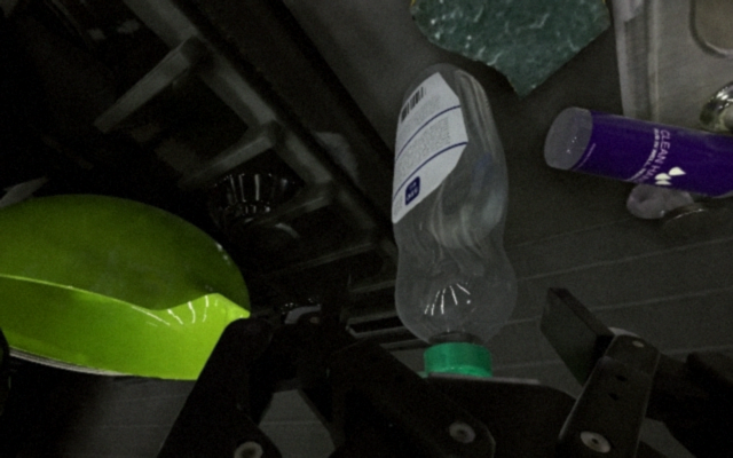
depth difference (the spot at (731, 221) farther than the stove grate at pixel (233, 81)):
13.8 centimetres
closer to camera (the purple bottle at pixel (644, 142) vs the spot at (138, 135)):
the purple bottle at pixel (644, 142)
the clear dish soap bottle at pixel (455, 205) depth value:
18.3 centimetres
the spot at (47, 297) camera distance:
28.7 centimetres
the spot at (249, 66)-the spot at (119, 194) closer to camera:
the spot at (249, 66)
